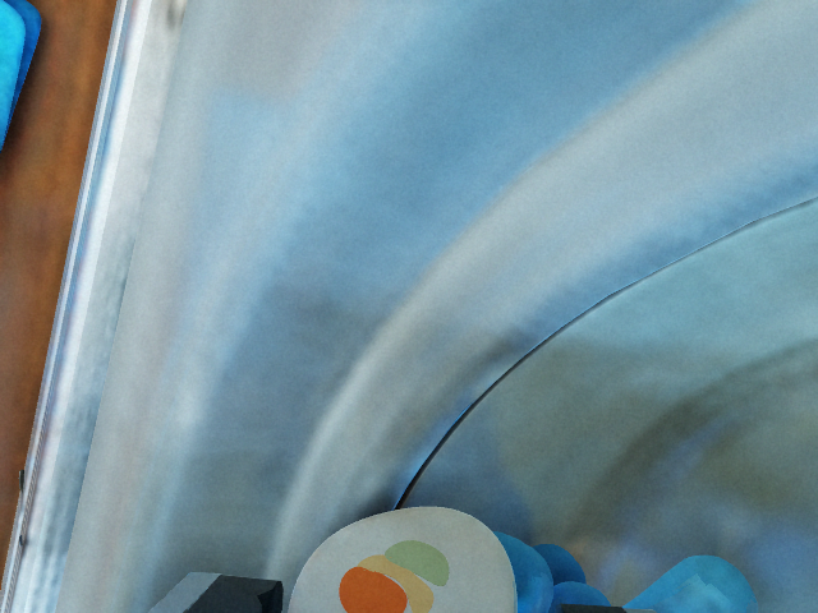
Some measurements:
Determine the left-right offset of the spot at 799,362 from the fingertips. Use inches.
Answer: right 3.5 inches
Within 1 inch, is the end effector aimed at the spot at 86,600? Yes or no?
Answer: no
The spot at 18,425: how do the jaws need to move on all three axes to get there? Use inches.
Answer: left 4.6 inches / up 0.9 inches / forward 2.2 inches
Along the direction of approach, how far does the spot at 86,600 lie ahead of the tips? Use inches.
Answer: approx. 0.6 inches
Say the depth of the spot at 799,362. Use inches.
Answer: approx. 4.6 inches
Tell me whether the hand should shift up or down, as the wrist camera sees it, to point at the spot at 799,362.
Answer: up
